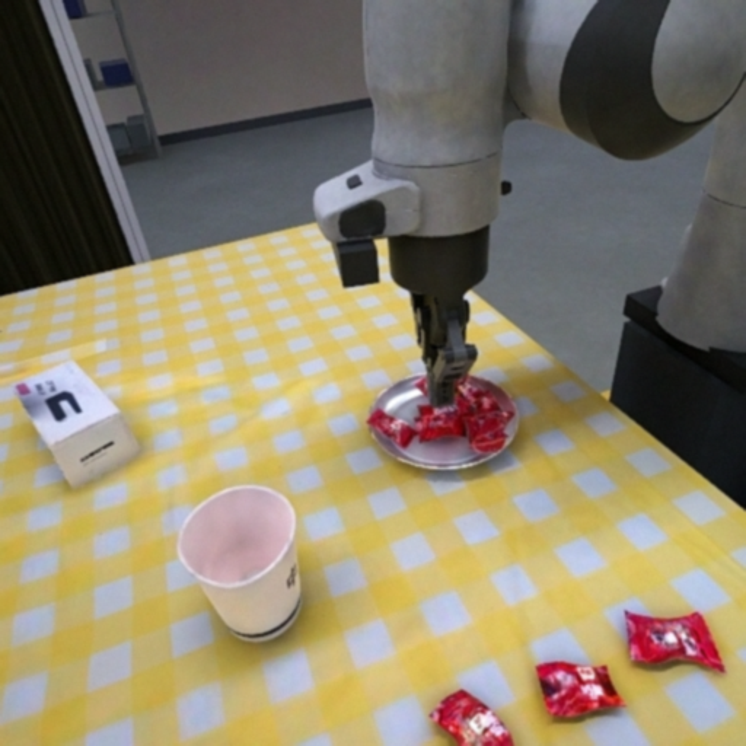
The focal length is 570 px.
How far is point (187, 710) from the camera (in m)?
0.355
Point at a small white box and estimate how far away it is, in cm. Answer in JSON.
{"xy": [57, 392], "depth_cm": 55.4}
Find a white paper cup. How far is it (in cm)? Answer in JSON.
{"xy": [235, 534], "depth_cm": 40.5}
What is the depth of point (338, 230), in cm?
37.8
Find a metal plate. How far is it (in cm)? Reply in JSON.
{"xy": [456, 458], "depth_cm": 50.5}
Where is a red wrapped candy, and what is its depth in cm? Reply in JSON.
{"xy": [423, 424], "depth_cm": 53.3}
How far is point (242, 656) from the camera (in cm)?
38.0
